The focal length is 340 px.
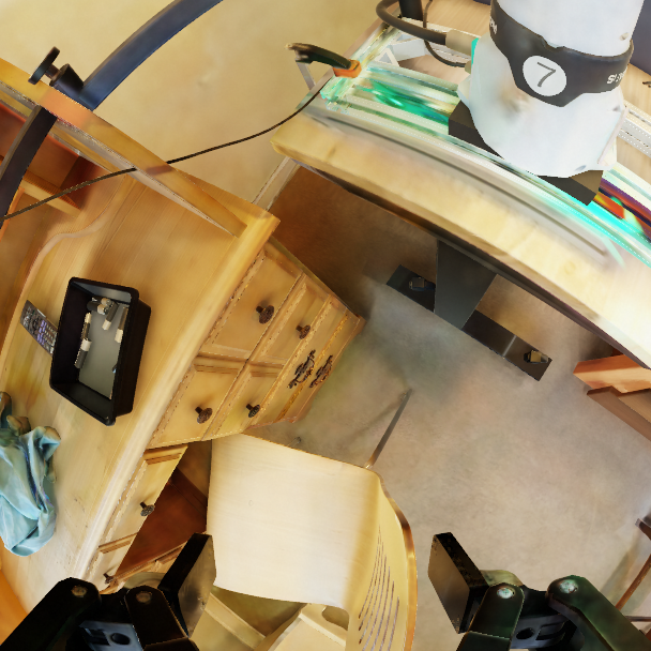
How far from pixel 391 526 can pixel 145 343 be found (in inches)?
15.11

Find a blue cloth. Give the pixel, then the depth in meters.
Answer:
(26,524), 0.359 meters

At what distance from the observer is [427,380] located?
104.3cm

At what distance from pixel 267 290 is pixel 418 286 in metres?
0.633

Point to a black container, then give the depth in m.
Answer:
(76, 389), 0.408 m

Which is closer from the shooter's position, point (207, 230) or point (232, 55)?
point (207, 230)

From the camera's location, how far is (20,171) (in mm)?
196

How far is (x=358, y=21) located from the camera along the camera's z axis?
1.020 m

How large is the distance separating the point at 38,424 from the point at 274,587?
62.2 centimetres

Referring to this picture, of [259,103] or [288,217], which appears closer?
[259,103]

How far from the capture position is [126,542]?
51.3cm

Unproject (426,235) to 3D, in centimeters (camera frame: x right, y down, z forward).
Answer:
(35.0, -30.8, 111.5)

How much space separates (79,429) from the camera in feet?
1.397

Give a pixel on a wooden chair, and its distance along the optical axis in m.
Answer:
(272, 501), 0.689 m

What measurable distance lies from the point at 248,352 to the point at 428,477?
2.532 ft

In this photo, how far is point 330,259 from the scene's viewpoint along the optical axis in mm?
1202

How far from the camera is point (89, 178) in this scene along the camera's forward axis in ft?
1.631

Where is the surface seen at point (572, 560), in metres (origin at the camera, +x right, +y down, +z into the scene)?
(0.862, 0.828, 0.776)

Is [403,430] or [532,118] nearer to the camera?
[532,118]

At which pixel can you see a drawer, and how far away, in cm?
(277, 354), 63.7 cm

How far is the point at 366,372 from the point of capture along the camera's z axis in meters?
1.103
